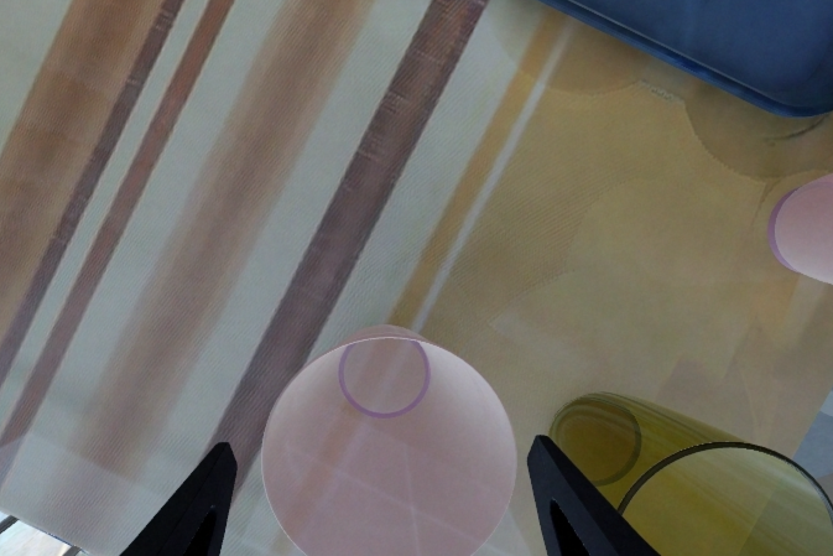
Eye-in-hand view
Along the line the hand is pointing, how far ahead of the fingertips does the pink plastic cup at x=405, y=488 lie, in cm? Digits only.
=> 0.8
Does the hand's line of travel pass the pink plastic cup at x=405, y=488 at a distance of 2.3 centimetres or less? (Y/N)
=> N
